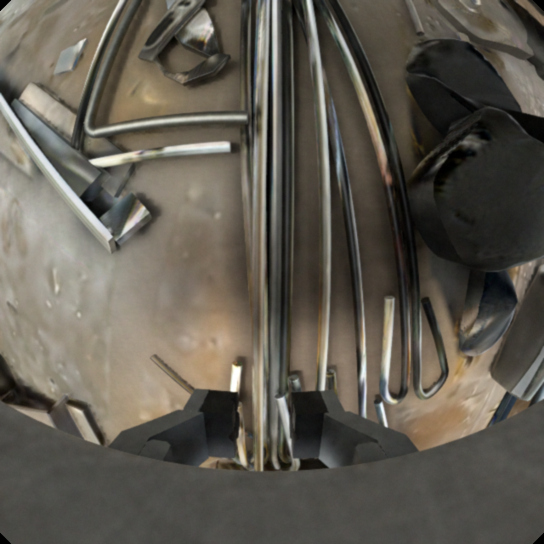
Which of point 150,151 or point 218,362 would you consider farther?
point 218,362

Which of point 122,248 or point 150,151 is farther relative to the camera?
point 122,248

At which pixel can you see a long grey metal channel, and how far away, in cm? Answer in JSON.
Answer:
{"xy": [119, 223], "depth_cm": 11.3}

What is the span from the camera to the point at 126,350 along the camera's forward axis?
0.474 feet

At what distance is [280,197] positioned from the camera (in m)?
0.119

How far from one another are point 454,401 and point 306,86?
0.252 m

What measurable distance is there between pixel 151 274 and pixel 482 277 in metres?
0.197

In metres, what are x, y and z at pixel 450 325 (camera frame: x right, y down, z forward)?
(0.120, 0.036, 0.144)

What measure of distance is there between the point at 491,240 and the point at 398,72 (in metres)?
0.111

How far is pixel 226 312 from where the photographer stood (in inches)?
5.48

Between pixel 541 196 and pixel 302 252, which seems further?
pixel 302 252

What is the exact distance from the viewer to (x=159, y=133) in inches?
4.63

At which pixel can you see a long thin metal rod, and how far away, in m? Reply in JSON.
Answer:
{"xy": [258, 259], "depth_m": 0.112}

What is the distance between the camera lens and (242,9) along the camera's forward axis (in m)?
0.095

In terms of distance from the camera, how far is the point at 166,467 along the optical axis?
0.103ft

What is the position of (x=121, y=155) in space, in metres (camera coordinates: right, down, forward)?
(-0.077, -0.060, 0.108)

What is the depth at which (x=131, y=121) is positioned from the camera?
0.103 meters

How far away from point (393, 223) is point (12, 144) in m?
0.274

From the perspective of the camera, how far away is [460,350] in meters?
0.149
